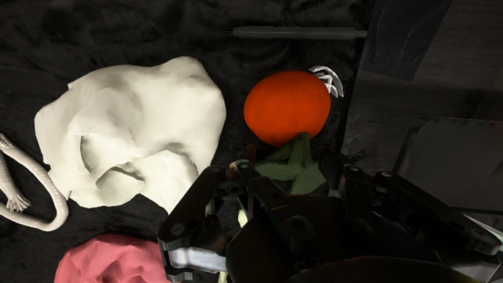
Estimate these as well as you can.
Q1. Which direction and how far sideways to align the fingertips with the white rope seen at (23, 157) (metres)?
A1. Left 0.329 m

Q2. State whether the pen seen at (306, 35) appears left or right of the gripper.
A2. Right

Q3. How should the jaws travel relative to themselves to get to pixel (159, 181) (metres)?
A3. Left 0.161 m, then down 0.066 m, then forward 0.052 m

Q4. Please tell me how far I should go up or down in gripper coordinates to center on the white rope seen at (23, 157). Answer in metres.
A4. Down 0.028 m

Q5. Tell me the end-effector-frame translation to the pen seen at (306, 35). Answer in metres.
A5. Right 0.022 m, then up 0.109 m, then forward 0.044 m

